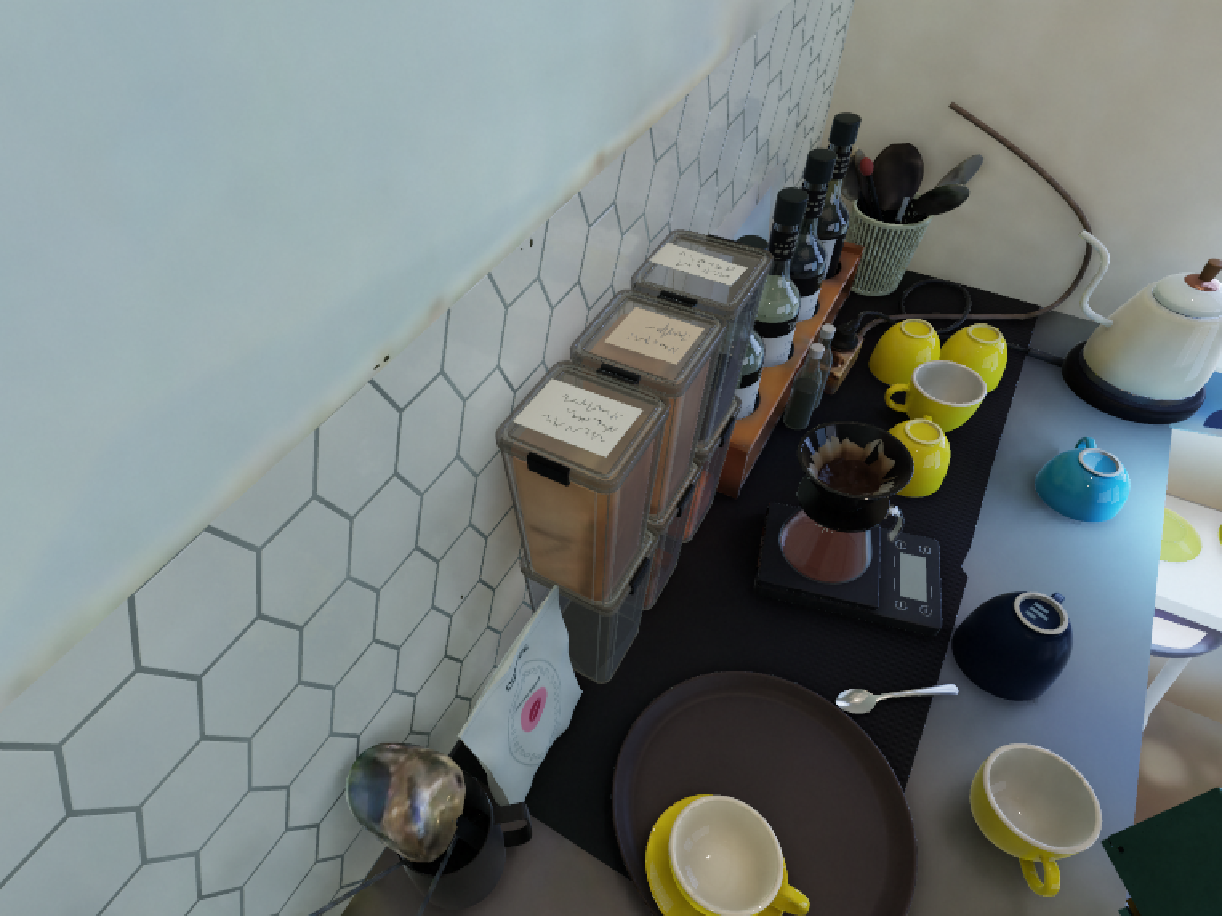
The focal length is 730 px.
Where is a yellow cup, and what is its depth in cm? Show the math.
Pixel: (729, 876)
Edge pixels: (669, 855), (783, 855)
Size in the image = 783 − 669 = 114 px
Actual size ≈ 9.6 cm
Distance from the camera = focal length × actual size / size in the image = 730 × 9.6 / 114 = 61.5 cm
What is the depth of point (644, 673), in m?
0.81
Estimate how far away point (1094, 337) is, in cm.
103.7
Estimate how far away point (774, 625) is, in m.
0.84
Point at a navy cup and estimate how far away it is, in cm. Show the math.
Pixel: (996, 641)
Edge pixels: (1012, 592), (1012, 701)
Size in the image = 701 − 592 = 109 px
Actual size ≈ 11.7 cm
Distance from the camera = focal length × actual size / size in the image = 730 × 11.7 / 109 = 78.4 cm
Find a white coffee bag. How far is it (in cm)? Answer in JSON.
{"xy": [534, 697], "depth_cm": 67.4}
